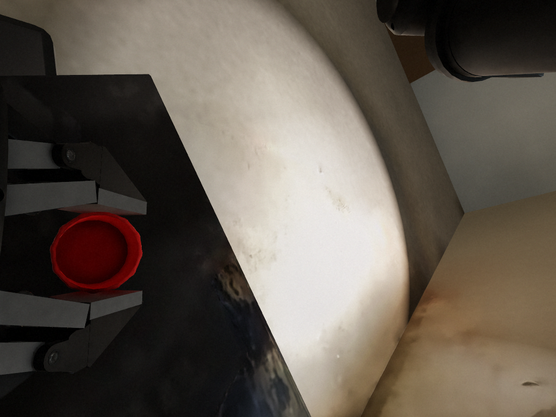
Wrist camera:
### Estimate the camera's range to pixel x=89, y=170. Report lengths in millimetres.
The depth is 118 millimetres.

### Distance of pixel x=107, y=315 from the lens? Report lengths in millimetres.
That's 127 millimetres.

### Pixel x=27, y=307 and pixel x=108, y=235: how much farther off is the second one? Report lengths in millimetres.
My estimate is 79 millimetres.

### Checking: how far is pixel x=107, y=315 from pixel x=440, y=31? Report lengths in millimetres.
Just about 307 millimetres.

